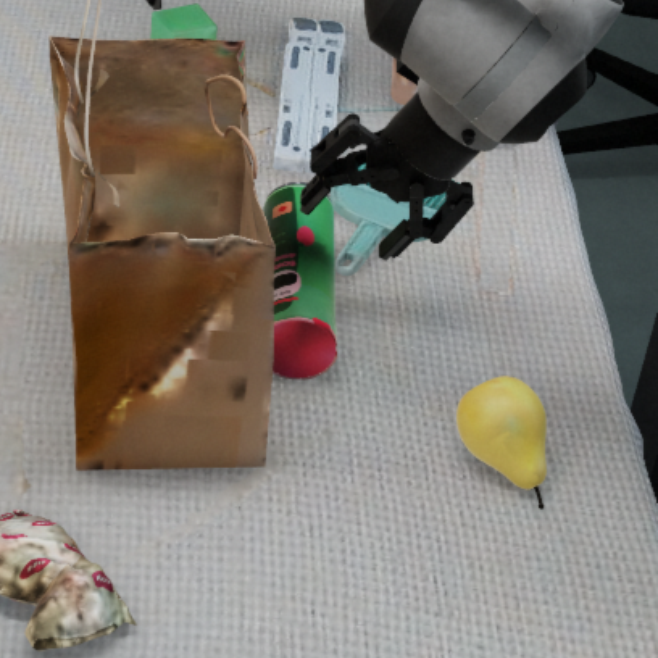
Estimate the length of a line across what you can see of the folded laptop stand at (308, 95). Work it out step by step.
True size ≈ 6.1 cm
Edge pixels: (280, 92), (336, 98)
Apparent size = sqrt((336 - 280)^2 + (98 - 92)^2) = 56 px
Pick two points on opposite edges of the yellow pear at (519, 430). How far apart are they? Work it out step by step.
True size ≈ 6.7 cm
Edge pixels: (491, 466), (541, 404)
Apparent size = sqrt((541 - 491)^2 + (466 - 404)^2) = 80 px
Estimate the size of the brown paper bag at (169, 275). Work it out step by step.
True size ≈ 37.8 cm
Edge pixels: (155, 38), (182, 467)
Apparent size = sqrt((182 - 155)^2 + (467 - 38)^2) = 430 px
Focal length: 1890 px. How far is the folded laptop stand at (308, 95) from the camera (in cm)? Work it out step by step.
Distance = focal length * true size / apparent size = 1890 * 6.1 / 56 = 205.9 cm
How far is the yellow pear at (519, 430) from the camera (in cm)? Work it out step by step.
Distance = focal length * true size / apparent size = 1890 * 6.7 / 80 = 158.3 cm
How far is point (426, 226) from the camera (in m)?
1.698
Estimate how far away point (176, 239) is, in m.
1.446
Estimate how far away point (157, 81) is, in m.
1.703
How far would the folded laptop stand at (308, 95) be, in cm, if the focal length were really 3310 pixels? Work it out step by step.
Distance = focal length * true size / apparent size = 3310 * 6.1 / 56 = 360.6 cm
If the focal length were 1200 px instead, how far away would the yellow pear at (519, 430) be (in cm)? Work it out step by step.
Distance = focal length * true size / apparent size = 1200 * 6.7 / 80 = 100.5 cm
